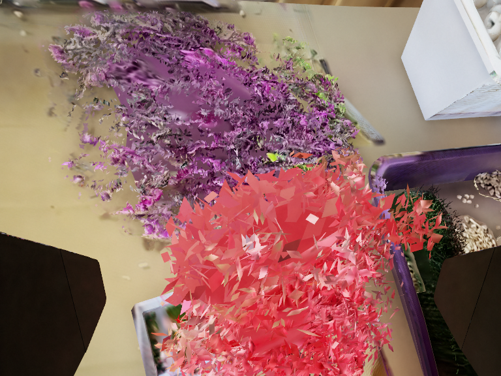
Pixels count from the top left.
In image terms, is point [211, 155] left of the end effector?
Yes
Would the tool's pointing direction hit within 10mm of point [346, 166]?
No
fingertips—point [51, 196] distance, in mm? Digits only.
271
in gripper-cam coordinates, is the red bonsai located at [282, 272] an up move or a down move?
down
